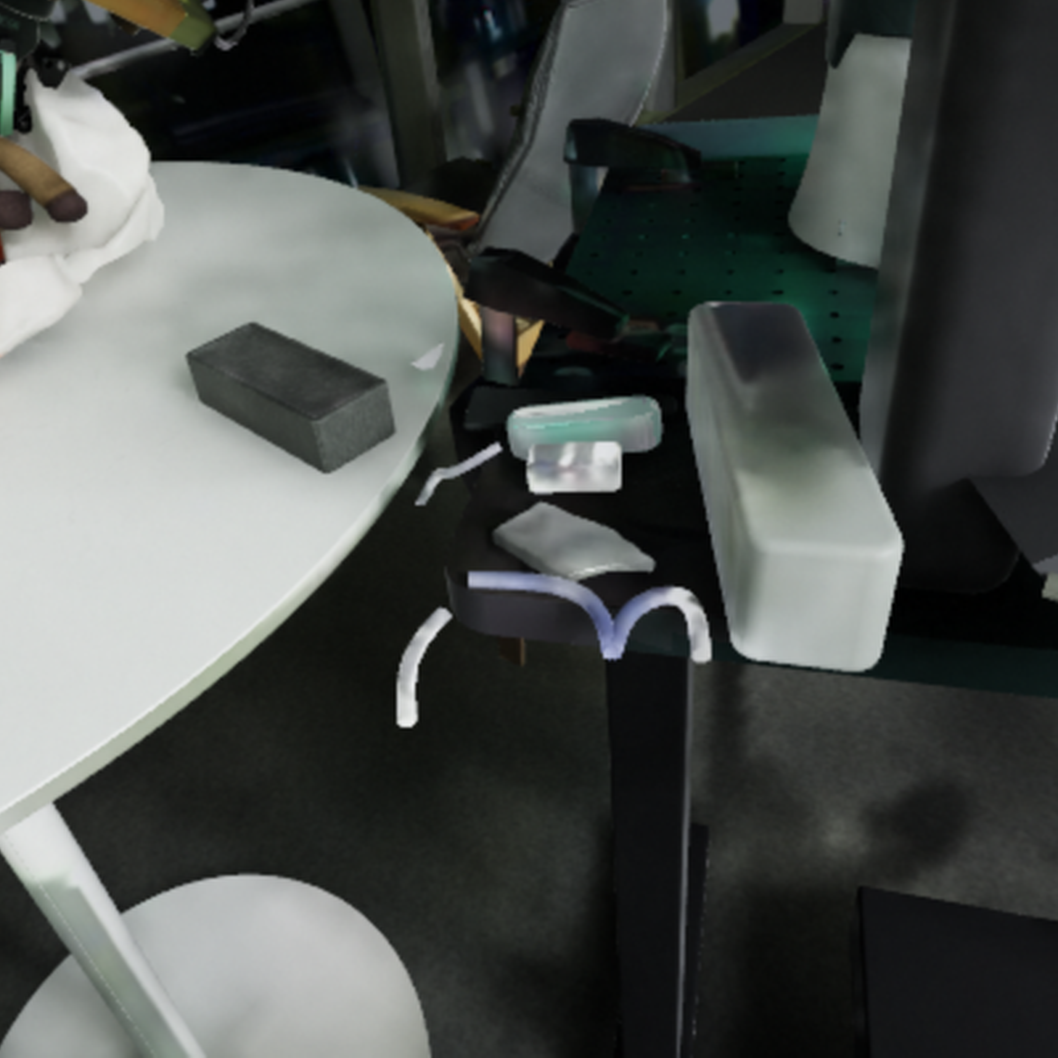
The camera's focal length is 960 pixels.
I need the width of the dark grey rectangular block near (x=263, y=392). Answer in centimetres. Digits only.
5.8
Report the depth value at the small case near (x=612, y=424). Answer in centimetres. Digits only.
41.0
Judging from the image, how far is the small white block near (x=554, y=464) from the long pale box near (x=837, y=540) in centimetres? Digits only.
13.4
which is deeper the long pale box near (x=837, y=540) or the small white block near (x=554, y=464)
small white block
